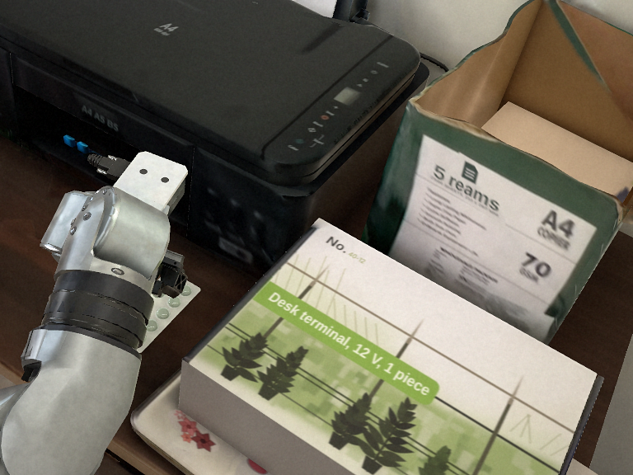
depth order the spot at (35, 79) vs the spot at (440, 128) - farther: the spot at (35, 79)
lens-to-spot at (443, 441) distance: 57.9 centimetres
farther from camera (the spot at (111, 197) vs the spot at (621, 284)): the spot at (621, 284)
nearer of the spot at (101, 411) and the spot at (508, 87): the spot at (101, 411)
the spot at (101, 411) → the spot at (440, 128) length: 36.8 centimetres
